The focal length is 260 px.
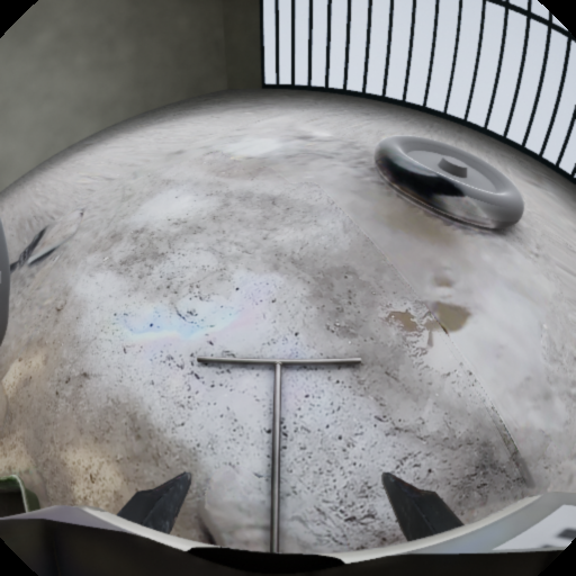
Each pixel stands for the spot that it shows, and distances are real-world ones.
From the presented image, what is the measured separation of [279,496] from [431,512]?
19.1 centimetres

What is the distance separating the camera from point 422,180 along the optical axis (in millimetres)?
510

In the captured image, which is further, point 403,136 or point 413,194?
point 403,136

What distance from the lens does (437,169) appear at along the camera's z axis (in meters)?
0.61

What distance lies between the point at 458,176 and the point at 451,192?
0.20 m

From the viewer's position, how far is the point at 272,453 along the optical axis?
22.8 cm

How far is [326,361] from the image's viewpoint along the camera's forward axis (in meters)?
0.30

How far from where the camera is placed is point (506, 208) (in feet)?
1.48

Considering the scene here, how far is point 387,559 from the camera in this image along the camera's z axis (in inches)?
0.34

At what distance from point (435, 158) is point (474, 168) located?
0.501ft

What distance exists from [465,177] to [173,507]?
2.848ft

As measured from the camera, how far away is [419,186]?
52.0cm

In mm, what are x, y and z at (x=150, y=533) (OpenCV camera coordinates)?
(-8, 14, 9)

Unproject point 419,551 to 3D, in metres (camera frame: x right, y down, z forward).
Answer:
(0.007, 0.015, 0.008)

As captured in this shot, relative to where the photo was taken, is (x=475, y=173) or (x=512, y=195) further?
(x=475, y=173)

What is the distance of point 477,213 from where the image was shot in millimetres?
468

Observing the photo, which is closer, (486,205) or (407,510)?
(407,510)
